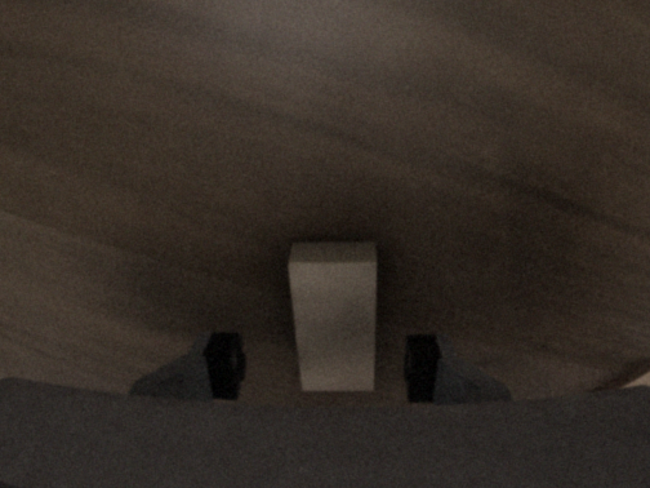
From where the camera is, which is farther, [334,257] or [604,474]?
[334,257]

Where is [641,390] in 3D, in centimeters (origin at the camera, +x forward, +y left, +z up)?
(9.7, -8.3, -3.9)

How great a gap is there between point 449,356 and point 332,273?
4.6cm

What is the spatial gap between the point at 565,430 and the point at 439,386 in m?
0.05

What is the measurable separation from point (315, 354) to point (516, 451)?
0.09 metres

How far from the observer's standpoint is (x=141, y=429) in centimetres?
9.5

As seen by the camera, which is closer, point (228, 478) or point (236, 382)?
point (228, 478)

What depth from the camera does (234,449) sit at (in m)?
0.09

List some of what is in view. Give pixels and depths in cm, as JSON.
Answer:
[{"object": "wooden block", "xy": [333, 302], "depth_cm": 15.4}]

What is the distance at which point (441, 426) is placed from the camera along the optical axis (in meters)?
0.10

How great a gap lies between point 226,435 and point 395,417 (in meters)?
0.04

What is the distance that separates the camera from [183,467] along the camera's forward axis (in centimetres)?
8.5

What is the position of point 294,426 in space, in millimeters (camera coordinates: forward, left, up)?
(97, 7, -41)

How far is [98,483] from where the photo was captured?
79mm

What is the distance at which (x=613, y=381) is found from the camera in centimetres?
19.0

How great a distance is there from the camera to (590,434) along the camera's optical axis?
0.282 feet

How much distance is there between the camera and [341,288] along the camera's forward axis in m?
0.15
